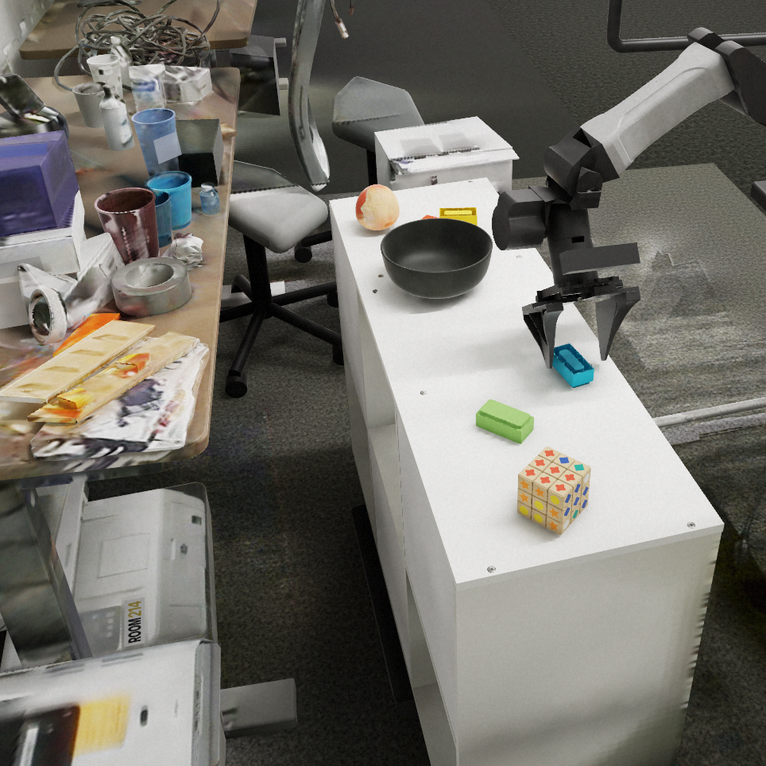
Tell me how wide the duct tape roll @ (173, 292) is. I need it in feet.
Width-wise, the duct tape roll @ (173, 292) comes in at 0.4 feet.
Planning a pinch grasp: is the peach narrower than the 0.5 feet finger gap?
Yes.
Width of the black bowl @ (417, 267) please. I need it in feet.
Edge to edge, the black bowl @ (417, 267) spans 0.5 feet.
